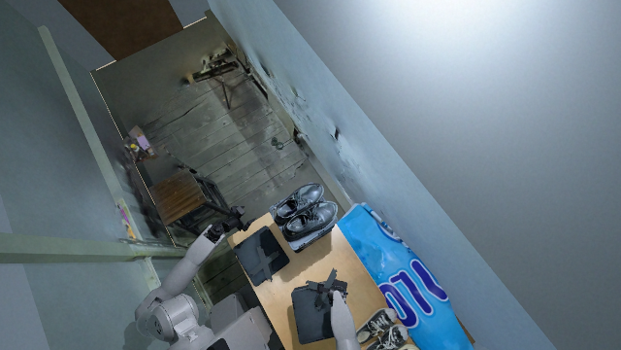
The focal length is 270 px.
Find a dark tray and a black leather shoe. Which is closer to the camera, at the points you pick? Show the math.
Dark tray: pixel (268, 242), depth ≈ 162.1 cm
Black leather shoe: pixel (277, 215), depth ≈ 124.5 cm
Comparison: 124.5 < 162.1
Closer to the camera: black leather shoe
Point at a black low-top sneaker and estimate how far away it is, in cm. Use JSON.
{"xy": [388, 316], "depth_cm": 146.9}
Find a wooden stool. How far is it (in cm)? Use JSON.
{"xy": [176, 206], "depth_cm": 187.5}
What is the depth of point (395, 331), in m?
1.448
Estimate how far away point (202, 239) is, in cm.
126.3
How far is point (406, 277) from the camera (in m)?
1.553
